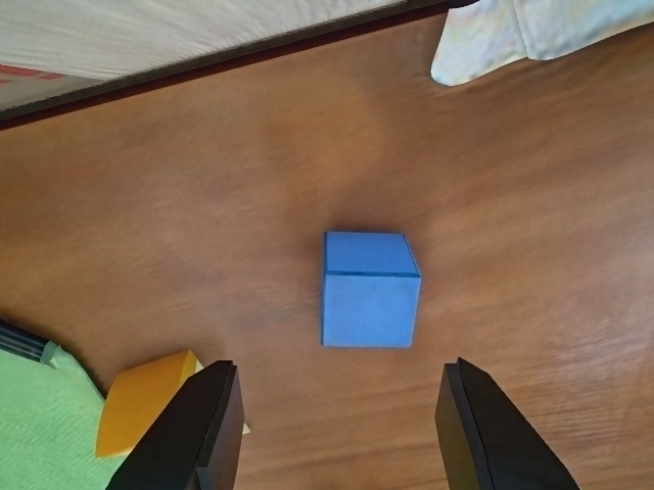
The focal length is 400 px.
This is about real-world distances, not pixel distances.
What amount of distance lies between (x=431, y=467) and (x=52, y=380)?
185 mm

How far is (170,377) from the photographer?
0.158 meters

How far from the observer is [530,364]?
0.566 feet

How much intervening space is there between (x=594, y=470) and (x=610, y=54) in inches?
8.01

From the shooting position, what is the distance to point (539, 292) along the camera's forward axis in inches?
6.10

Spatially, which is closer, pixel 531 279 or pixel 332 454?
pixel 531 279

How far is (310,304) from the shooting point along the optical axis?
0.157m

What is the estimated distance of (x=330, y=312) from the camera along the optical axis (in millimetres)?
124

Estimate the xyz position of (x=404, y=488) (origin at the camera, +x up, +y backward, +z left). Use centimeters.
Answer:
(-13.1, -21.4, -4.2)

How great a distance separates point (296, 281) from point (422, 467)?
0.424 ft

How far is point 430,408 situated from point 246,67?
0.163 metres

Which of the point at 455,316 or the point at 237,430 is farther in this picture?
the point at 455,316

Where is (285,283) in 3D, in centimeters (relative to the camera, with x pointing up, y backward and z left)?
(-1.5, -15.3, 1.6)

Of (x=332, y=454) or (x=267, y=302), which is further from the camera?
(x=332, y=454)

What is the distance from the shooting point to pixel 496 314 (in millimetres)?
160

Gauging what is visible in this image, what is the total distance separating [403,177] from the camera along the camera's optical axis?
133 millimetres

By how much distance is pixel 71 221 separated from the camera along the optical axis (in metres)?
0.140

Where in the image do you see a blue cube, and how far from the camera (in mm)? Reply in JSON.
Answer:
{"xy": [356, 316], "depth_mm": 124}
